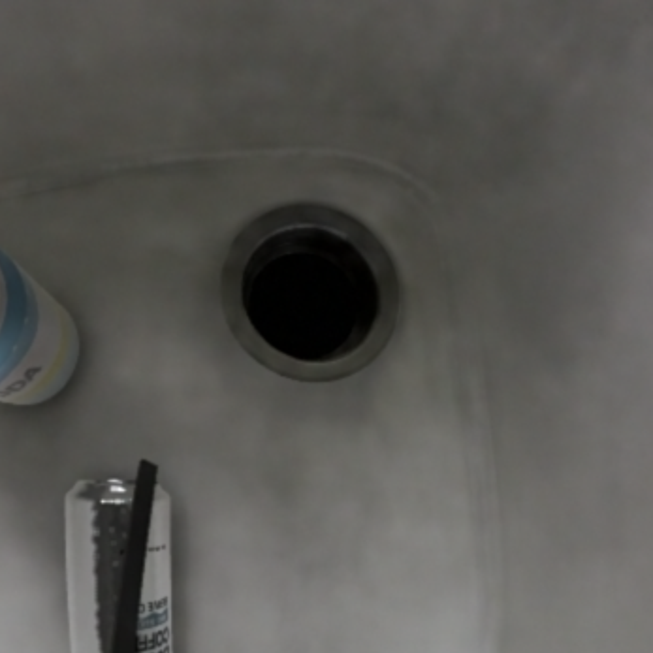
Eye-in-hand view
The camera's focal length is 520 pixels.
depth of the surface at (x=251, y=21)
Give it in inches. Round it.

8 inches.

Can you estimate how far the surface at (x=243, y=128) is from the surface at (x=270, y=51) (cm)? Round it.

7 centimeters.

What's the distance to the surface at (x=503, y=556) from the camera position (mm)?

286 millimeters.

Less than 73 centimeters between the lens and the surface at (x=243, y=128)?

Yep.

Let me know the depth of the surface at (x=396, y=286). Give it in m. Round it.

0.33 meters.

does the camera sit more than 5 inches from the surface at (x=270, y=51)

Yep.

